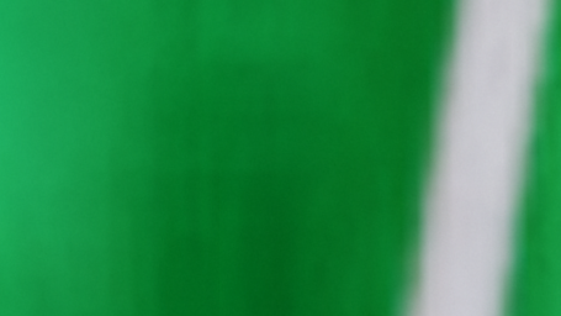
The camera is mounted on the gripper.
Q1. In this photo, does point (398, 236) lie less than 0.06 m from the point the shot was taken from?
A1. Yes

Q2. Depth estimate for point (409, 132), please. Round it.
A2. Approximately 0.03 m.

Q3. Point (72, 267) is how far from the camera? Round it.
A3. Depth: 0.03 m.

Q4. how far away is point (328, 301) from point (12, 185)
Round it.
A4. Roughly 0.01 m.

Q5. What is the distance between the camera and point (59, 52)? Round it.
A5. 0.03 m from the camera.

